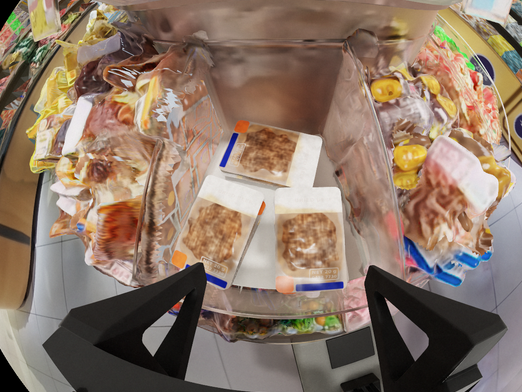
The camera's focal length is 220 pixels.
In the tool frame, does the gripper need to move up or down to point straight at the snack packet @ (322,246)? Down.
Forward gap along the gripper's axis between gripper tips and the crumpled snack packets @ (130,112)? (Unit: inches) 3.1 inches.
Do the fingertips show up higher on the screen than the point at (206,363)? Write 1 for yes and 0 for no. 1.
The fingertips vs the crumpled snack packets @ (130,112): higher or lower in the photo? Lower.
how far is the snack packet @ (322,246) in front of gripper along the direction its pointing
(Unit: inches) 4.5 inches.
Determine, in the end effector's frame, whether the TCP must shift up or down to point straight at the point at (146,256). Down.
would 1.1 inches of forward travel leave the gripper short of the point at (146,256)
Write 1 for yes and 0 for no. 1
